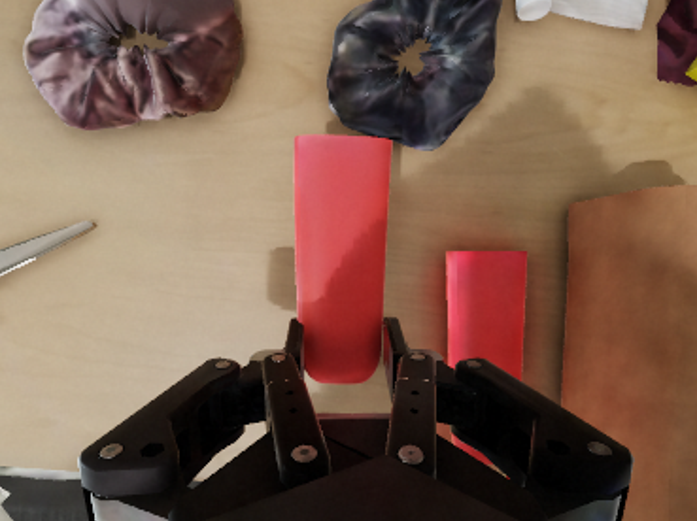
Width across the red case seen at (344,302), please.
3.8 cm.
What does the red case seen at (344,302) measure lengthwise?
10.5 cm.
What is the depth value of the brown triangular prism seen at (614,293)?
22.7 cm.
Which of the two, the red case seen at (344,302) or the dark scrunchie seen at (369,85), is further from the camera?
The dark scrunchie.
